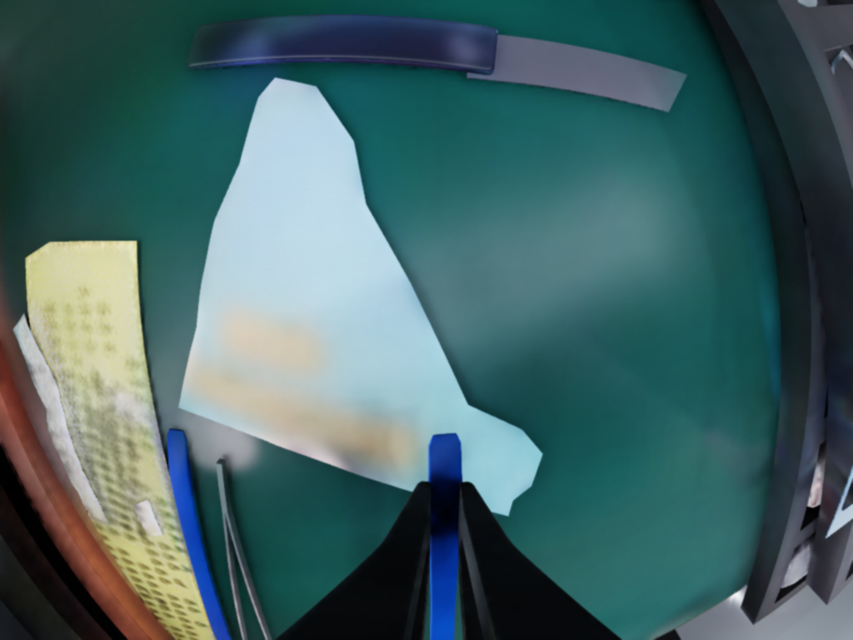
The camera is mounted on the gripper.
How long is a straight line from the fingertips to the light blue scrap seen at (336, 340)?
[1] 1.9 centimeters
[2] 1.1 centimeters
[3] 5.3 centimeters
[4] 3.1 centimeters
[3]
Left or right: where is the dark blue knife relative to the jaws?
[1] right
[2] left
[2]
Distance from the jaw tips to the yellow sheet seen at (67, 362) along the approach axis?
1.6 centimeters.
Looking through the gripper camera, what's the vertical distance between the gripper's aim line and the dark blue knife?
[1] 11.7 centimeters up
[2] 11.7 centimeters down
[1]
Relative to my gripper, is the blue stick seen at (187, 495) on the left or the right?
[1] left
[2] right
[1]
From the wrist camera view, how far is the metal tweezers from the fingertips?
[1] 8.0 centimeters
[2] 17.3 centimeters
[1]
Is the yellow sheet seen at (67, 362) right of the gripper or left of it?
[1] right
[2] left
[2]
